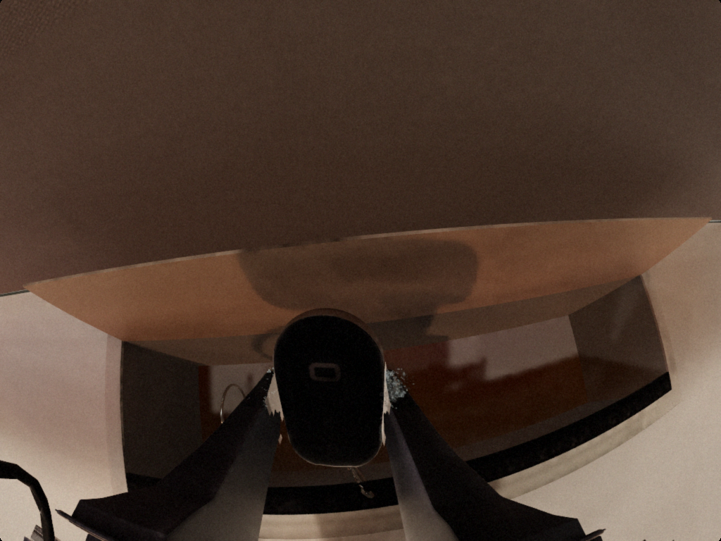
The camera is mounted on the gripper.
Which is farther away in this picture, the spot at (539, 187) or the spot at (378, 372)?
The spot at (539, 187)

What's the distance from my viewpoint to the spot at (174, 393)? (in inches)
7.7 inches

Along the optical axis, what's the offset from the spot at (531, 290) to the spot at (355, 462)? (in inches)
-2.0 inches

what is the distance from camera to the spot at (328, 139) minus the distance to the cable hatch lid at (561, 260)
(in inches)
-1.3 inches

